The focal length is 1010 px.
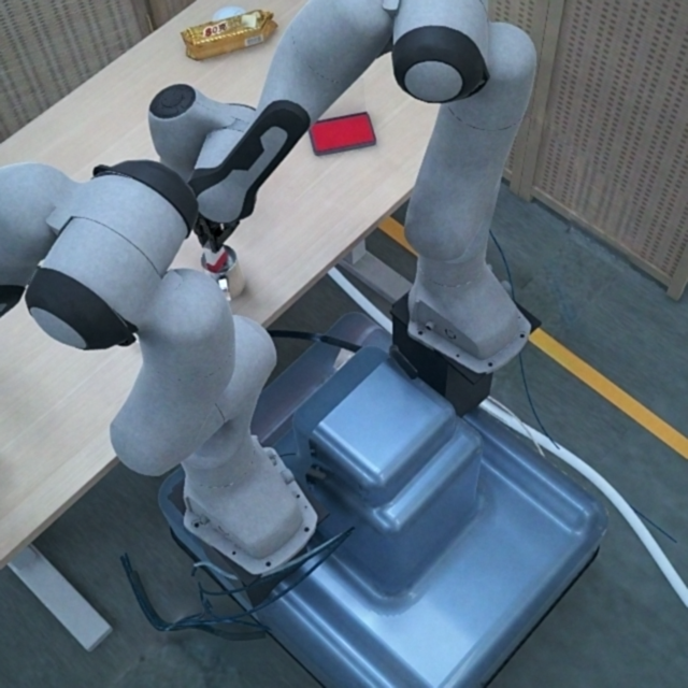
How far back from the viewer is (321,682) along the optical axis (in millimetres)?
1997

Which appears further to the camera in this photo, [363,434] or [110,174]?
[363,434]

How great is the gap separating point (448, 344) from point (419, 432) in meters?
0.18

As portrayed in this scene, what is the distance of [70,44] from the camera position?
2.55m

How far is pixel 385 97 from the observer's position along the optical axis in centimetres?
204.9

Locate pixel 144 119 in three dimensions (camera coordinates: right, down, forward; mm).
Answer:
(-403, -453, 2049)

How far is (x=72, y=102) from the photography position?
2083 millimetres

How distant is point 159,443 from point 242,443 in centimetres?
18.0

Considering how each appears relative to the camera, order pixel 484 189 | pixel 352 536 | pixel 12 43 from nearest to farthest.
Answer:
pixel 484 189 → pixel 352 536 → pixel 12 43

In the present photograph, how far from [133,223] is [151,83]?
1167 millimetres

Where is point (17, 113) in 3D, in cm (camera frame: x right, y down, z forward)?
(-84.9, -60.0, 263.9)

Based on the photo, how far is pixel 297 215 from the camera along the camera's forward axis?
1.91 m

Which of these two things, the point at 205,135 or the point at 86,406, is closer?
the point at 205,135

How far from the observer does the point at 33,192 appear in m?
1.04

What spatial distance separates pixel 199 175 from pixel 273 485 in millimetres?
477

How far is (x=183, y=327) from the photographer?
3.501 ft

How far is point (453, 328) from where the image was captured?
1.70m
